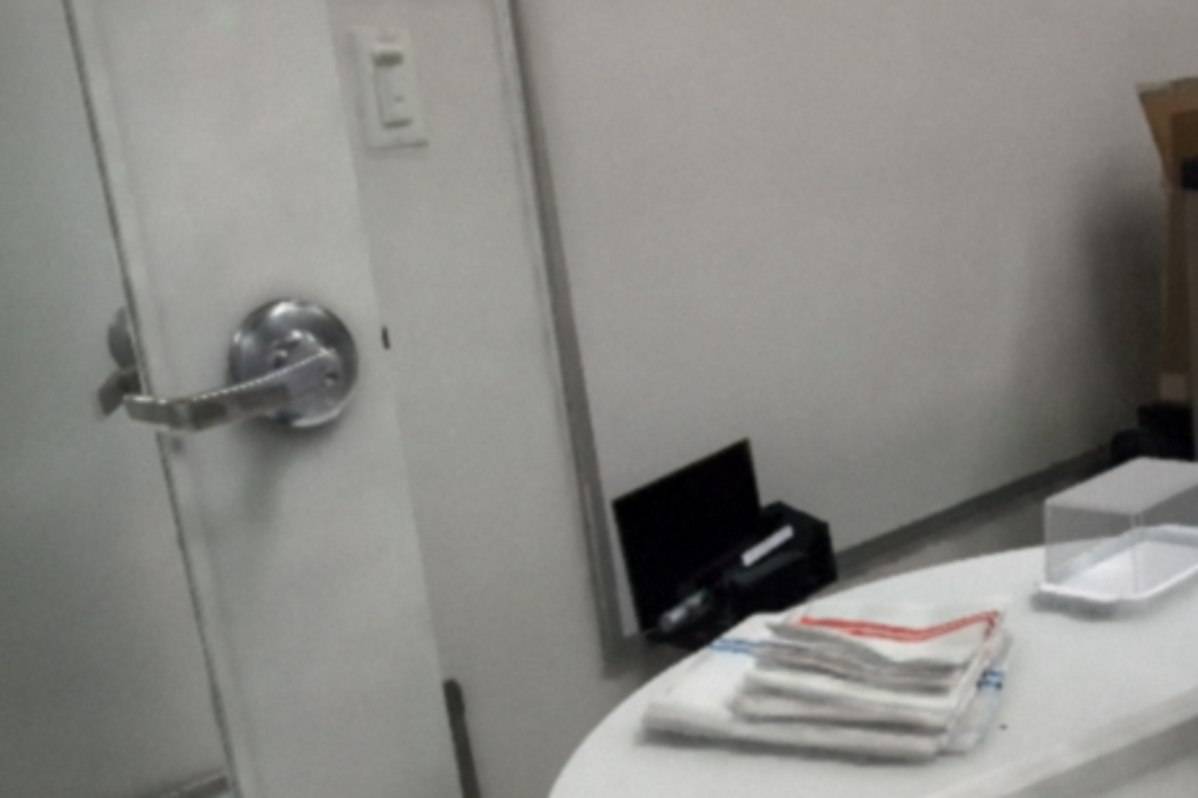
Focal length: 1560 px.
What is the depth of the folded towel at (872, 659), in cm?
100.2
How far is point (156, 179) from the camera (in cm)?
102.3
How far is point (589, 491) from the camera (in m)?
1.633
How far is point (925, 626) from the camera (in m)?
1.052
